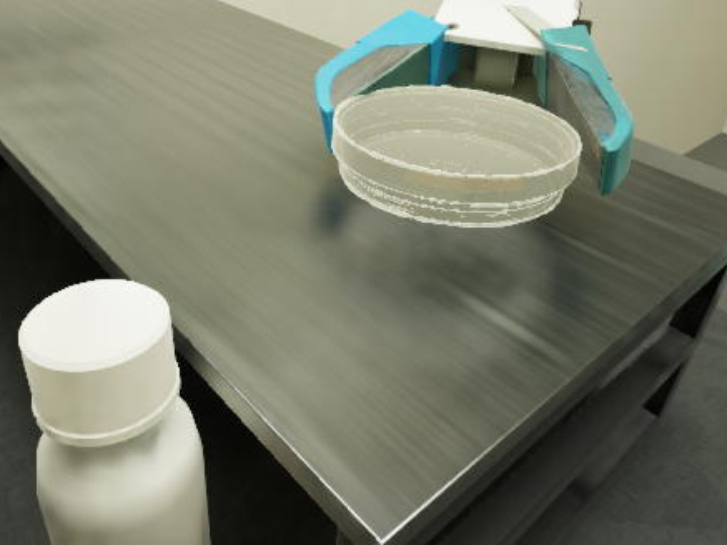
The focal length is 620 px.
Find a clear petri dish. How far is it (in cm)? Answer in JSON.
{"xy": [474, 142], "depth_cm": 24.0}
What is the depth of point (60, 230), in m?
0.501
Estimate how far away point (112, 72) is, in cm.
39.0
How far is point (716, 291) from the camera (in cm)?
31.5
